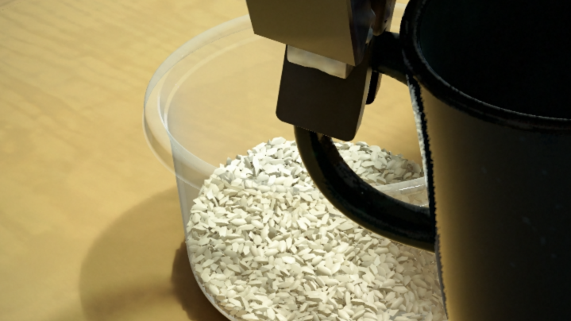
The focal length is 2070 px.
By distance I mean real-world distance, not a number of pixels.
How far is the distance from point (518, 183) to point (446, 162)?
2.4 cm

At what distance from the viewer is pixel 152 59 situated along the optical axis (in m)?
0.909

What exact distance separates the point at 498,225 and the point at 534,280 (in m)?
0.016

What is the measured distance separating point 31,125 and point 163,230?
0.335 feet

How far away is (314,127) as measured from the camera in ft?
1.772

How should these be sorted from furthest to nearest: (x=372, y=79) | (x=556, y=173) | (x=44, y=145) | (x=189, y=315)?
(x=44, y=145)
(x=189, y=315)
(x=372, y=79)
(x=556, y=173)

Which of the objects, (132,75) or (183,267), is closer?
(183,267)

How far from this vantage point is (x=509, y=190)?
484 mm

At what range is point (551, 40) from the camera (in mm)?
557

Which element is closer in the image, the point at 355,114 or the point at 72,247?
the point at 355,114

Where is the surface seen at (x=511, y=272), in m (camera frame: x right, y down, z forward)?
(0.055, 0.027, 0.501)

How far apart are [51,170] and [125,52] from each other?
0.326 feet

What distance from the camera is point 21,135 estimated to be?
85.9cm

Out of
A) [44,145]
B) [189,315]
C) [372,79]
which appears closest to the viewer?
[372,79]

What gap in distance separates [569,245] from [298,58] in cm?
8.3

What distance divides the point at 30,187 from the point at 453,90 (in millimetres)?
370

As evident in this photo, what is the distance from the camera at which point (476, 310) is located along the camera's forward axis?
52.0 cm

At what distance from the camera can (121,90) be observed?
2.911 feet

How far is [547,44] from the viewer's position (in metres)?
0.557

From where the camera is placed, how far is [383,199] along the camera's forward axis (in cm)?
56.7

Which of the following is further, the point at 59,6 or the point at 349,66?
the point at 59,6

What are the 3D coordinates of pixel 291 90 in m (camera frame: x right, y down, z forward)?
(0.001, -0.018, 0.535)

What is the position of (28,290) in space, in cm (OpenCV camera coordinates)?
(-9.5, 4.8, 76.4)
